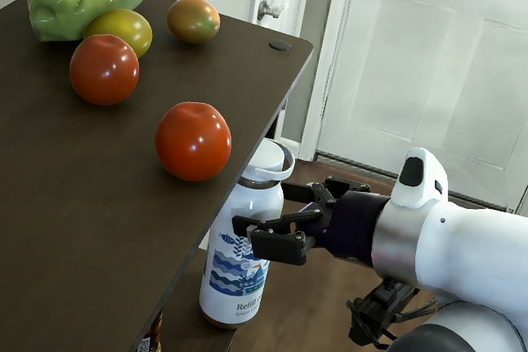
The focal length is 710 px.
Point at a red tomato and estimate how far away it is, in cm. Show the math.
Position in the image: (116, 66)
Opposite edges: (104, 34), (104, 105)
Apparent size = 105 - 34 = 71 px
Physical size: about 5.8 cm
Depth = focal length * physical size / apparent size = 710 * 5.8 / 71 = 58.0 cm
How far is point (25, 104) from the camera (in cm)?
58.3
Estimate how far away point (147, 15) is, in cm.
75.3
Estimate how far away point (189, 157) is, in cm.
51.8
